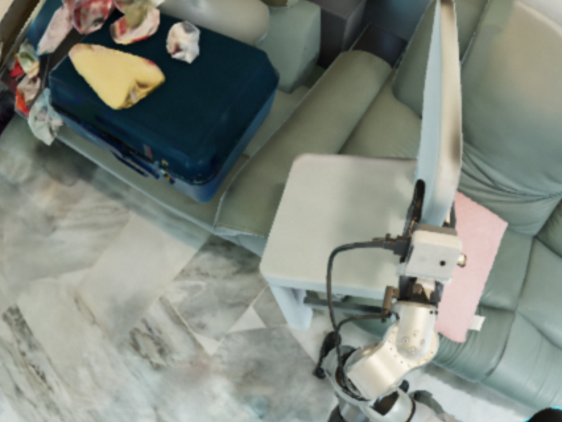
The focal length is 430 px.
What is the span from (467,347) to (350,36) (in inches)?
45.81

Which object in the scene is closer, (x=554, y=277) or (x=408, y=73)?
(x=408, y=73)

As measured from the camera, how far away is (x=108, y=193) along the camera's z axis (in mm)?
1830

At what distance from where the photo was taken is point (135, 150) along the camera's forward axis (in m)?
1.169

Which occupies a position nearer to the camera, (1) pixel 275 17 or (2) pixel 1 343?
(1) pixel 275 17

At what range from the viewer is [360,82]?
1320mm

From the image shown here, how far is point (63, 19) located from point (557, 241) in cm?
187.2

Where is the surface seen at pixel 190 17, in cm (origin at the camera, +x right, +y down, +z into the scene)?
(-29.3, -62.9, 127.0)

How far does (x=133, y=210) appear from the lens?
1.809 meters

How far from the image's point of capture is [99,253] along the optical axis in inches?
69.07

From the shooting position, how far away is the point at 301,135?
1.256 m

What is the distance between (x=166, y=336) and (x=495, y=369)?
4.108 feet

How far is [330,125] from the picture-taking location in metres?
1.262

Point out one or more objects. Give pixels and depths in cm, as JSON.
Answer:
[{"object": "yellow wedge", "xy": [127, 79], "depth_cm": 108.1}]

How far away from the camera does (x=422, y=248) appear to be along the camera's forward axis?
0.377 metres

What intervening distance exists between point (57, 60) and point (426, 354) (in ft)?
5.076

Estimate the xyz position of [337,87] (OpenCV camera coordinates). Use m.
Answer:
(0.180, -0.393, 1.315)

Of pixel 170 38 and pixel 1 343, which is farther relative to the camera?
pixel 1 343
